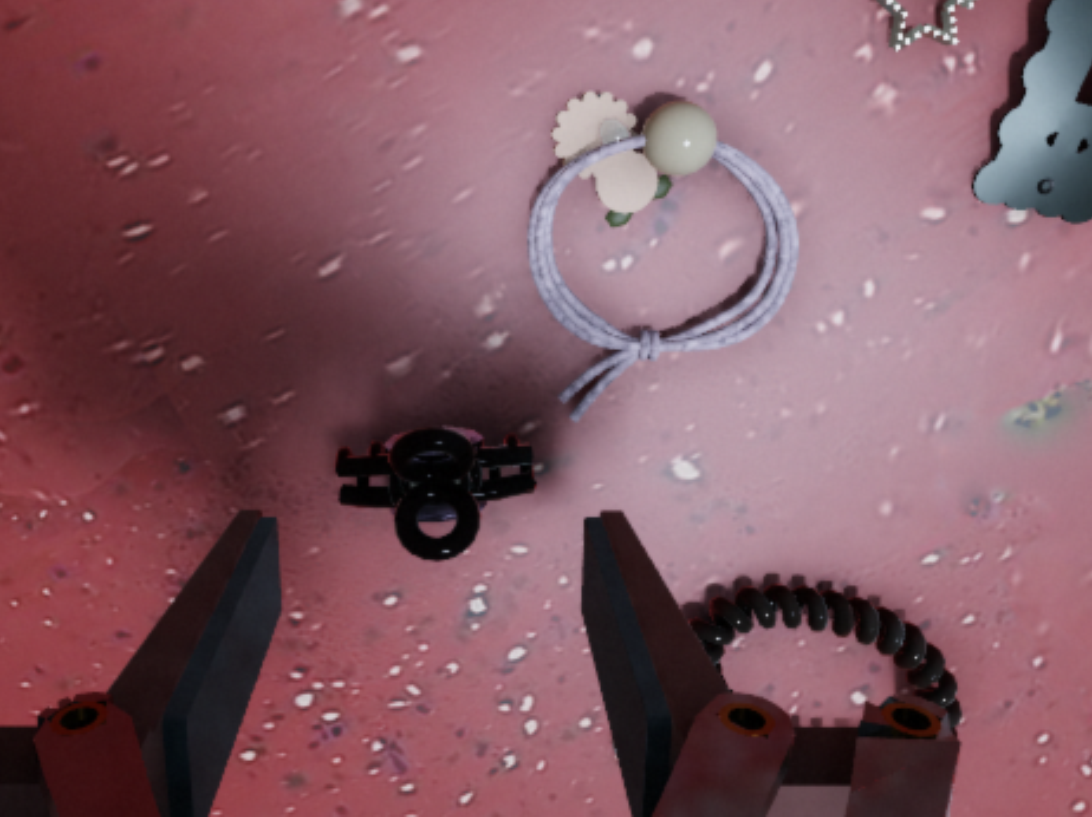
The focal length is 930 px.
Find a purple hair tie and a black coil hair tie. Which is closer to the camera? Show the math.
Purple hair tie: pixel (679, 142), depth ≈ 17.6 cm
Black coil hair tie: pixel (915, 671), depth ≈ 21.1 cm
Depths: 17.6 < 21.1
Closer: purple hair tie
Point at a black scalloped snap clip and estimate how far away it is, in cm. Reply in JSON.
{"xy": [1050, 76], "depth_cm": 18.2}
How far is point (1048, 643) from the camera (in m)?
0.22
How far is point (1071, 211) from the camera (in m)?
0.19
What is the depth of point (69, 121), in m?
0.19
